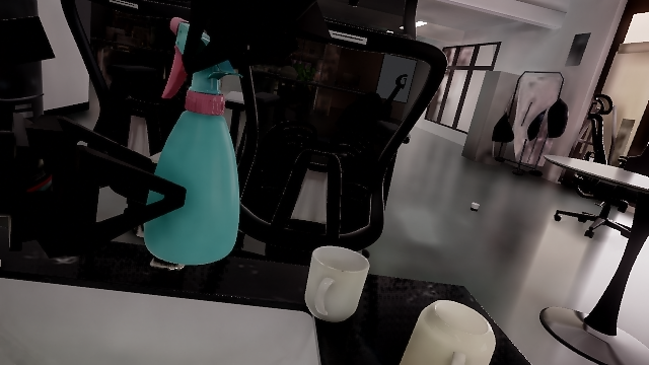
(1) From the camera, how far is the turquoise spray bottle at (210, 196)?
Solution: approximately 0.32 m
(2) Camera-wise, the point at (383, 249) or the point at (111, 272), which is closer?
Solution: the point at (111, 272)
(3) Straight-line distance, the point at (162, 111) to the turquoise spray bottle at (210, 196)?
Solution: approximately 1.18 m
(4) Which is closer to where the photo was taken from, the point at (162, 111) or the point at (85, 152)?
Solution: the point at (85, 152)
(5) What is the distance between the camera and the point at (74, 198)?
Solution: approximately 0.23 m
